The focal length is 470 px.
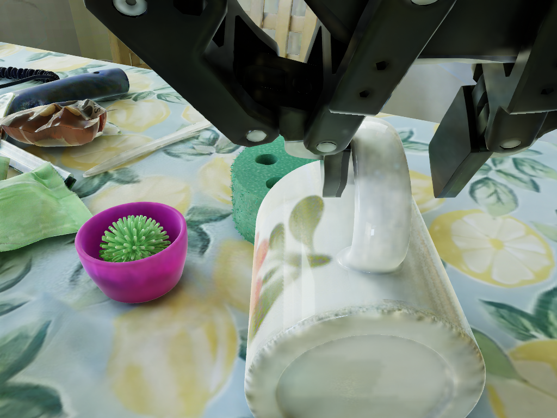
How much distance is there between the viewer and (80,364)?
22.5 cm

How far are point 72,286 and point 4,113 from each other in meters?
0.23

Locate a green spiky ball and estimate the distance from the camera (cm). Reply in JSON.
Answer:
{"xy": [143, 241], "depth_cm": 25.9}

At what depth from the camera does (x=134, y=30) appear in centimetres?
8.4

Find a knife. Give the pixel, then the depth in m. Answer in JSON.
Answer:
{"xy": [138, 149], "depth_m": 0.405}

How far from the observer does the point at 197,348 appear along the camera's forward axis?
233mm

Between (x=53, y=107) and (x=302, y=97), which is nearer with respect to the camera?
(x=302, y=97)

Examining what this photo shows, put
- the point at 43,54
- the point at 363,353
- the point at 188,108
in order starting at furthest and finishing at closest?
1. the point at 43,54
2. the point at 188,108
3. the point at 363,353

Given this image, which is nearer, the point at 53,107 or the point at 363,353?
the point at 363,353

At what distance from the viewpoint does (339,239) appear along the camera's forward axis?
0.17 meters

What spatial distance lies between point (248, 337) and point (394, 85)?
0.11 meters

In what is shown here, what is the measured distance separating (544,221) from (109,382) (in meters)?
0.29

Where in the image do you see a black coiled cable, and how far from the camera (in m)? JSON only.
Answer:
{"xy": [29, 75], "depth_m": 0.557}

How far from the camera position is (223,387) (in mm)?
214

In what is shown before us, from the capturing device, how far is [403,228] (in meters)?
0.14

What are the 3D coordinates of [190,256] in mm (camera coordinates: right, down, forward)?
(-55, 29, 292)

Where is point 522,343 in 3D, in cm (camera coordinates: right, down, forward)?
(12.1, 6.7, 23.4)

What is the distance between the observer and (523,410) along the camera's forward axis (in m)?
0.20

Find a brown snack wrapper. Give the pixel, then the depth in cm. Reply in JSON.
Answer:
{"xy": [53, 128], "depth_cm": 38.4}

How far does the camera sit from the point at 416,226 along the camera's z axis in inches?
7.48

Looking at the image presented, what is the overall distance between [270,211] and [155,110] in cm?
31.8
